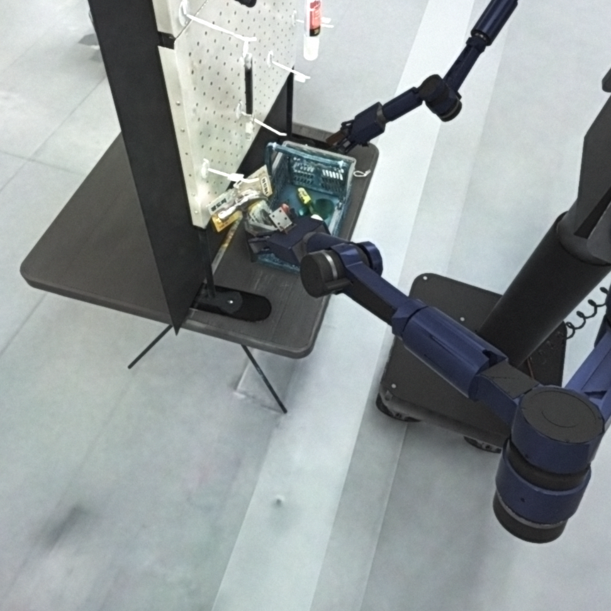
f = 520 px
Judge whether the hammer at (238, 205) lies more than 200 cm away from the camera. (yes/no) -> No
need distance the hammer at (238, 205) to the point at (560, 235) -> 69.2 cm
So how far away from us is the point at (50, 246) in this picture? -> 134.5 cm
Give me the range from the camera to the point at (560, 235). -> 112.6 cm
